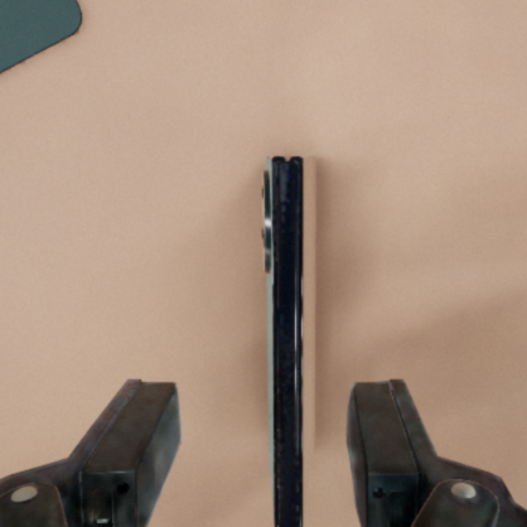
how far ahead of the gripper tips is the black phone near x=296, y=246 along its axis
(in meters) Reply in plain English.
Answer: The approach-axis offset between the TCP and the black phone near x=296, y=246 is 0.050 meters.
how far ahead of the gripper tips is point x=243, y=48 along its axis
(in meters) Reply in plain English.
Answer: The approach-axis offset between the TCP and point x=243, y=48 is 0.124 meters.
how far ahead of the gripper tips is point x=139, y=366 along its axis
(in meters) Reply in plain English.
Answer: The approach-axis offset between the TCP and point x=139, y=366 is 0.124 meters.
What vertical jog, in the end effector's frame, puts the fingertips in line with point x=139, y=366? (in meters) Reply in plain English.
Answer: For the arm to point straight at point x=139, y=366, its up/down shift in the end effector's frame is 0.039 meters down.
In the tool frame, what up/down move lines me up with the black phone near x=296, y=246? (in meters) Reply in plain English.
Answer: The TCP, moving up or down in the tool frame to center on the black phone near x=296, y=246, needs to go 0.040 meters up.
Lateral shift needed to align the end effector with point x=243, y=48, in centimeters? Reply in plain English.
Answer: For the fingers to line up with point x=243, y=48, the hand should shift 1.9 centimeters to the left.
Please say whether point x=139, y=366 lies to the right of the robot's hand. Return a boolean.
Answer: False
